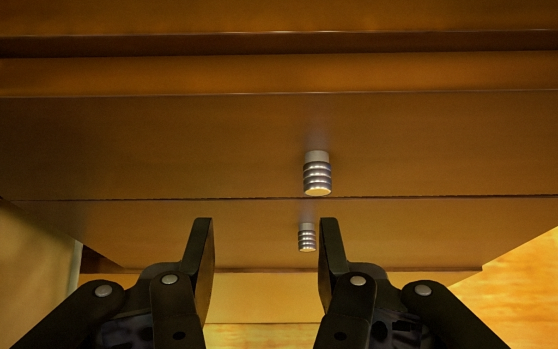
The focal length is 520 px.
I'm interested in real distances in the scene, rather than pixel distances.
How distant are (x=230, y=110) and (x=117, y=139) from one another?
56 mm

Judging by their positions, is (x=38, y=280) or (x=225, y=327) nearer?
(x=38, y=280)

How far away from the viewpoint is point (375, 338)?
0.15 metres

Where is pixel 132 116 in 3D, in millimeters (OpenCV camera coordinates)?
(-56, -22, 197)

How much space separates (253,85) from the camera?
18.3 cm

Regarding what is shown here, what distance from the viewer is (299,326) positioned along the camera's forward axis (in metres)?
1.19

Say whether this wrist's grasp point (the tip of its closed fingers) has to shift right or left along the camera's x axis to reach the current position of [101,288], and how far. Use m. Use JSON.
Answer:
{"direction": "left", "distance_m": 0.045}

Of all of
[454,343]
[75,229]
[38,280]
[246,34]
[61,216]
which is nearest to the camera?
[454,343]

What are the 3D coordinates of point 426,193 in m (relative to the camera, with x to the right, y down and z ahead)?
(0.082, 0.010, 0.288)

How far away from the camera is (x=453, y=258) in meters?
0.47

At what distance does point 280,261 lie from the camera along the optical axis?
1.560 ft

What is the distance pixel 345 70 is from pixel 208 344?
43.21 inches

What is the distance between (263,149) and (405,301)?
0.10m

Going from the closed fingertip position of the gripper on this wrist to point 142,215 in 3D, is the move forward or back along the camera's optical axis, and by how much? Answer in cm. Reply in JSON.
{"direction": "forward", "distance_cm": 13.0}

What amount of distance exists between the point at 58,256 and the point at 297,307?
50.0 centimetres

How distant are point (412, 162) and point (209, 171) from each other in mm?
97

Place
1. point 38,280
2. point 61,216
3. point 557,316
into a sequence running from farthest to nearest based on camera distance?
point 557,316, point 38,280, point 61,216

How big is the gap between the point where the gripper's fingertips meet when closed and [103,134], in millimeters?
80

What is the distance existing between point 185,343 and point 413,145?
14.2 cm

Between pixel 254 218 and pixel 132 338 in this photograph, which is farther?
pixel 254 218

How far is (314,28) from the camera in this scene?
0.18 metres

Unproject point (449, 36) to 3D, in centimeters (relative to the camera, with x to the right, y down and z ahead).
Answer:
(5.9, -4.7, 17.8)

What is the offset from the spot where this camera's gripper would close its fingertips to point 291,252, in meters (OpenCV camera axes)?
(0.015, 0.041, 0.237)

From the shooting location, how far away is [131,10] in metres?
0.18

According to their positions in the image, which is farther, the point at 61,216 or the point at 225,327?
the point at 225,327

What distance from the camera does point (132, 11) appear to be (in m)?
0.18

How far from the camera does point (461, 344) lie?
12.7 cm
